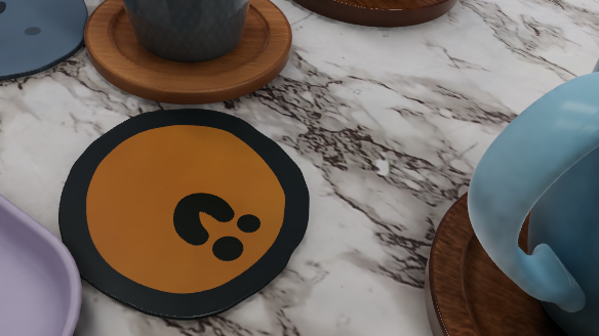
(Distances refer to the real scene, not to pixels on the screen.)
Pixel (5, 72) lies at a distance from pixel (249, 32) of about 103 millimeters.
The distance from the camera to pixel (442, 90) is 260 millimeters.
The depth of pixel (415, 196) is 213 millimeters.
The depth at pixel (162, 203) is 198 millimeters.
